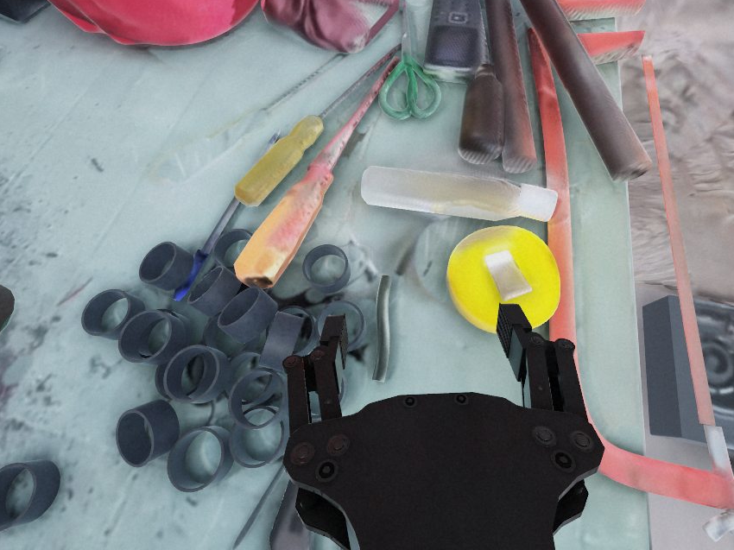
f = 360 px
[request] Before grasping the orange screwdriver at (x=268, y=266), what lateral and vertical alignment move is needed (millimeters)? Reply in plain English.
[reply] That's 86 millimeters to the left and 1 millimeter up.
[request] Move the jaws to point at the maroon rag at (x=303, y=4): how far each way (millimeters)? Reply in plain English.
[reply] I'd say 91 millimeters to the left and 153 millimeters up.
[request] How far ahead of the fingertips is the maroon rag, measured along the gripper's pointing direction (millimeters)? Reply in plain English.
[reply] 258 millimeters more.
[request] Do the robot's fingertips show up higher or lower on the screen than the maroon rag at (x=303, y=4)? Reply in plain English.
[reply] In the camera image, the robot's fingertips appear lower than the maroon rag at (x=303, y=4).
